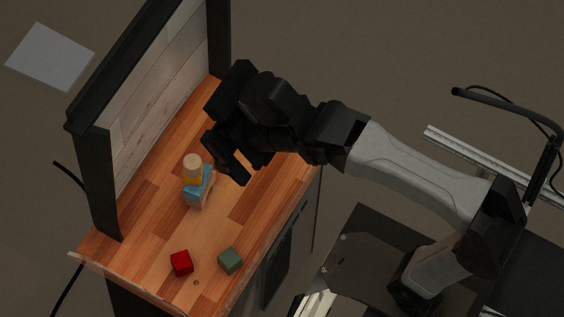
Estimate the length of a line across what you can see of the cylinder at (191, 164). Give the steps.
Actual span ≈ 4.0 cm
Edges: (191, 153), (193, 178)
Apparent span = sqrt((193 - 191)^2 + (178 - 153)^2) = 25 px
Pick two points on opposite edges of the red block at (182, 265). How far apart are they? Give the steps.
Actual span ≈ 3.8 cm
Edges: (178, 252), (186, 274)
Apparent span = sqrt((186 - 178)^2 + (274 - 252)^2) = 23 px
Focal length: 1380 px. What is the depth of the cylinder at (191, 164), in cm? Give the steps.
Distance = focal length * actual span / apparent span = 1380 * 4.0 / 25 = 220.8 cm
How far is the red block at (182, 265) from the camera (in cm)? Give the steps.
Distance = focal length * actual span / apparent span = 1380 * 3.8 / 23 = 228.0 cm
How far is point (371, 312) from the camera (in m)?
2.17
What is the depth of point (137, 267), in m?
2.18
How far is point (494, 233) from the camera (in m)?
1.75
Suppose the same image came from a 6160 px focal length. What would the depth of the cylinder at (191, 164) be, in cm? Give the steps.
Distance = focal length * actual span / apparent span = 6160 * 4.0 / 25 = 985.6 cm
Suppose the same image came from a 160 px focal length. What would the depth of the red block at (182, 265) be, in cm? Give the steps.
Distance = focal length * actual span / apparent span = 160 * 3.8 / 23 = 26.4 cm
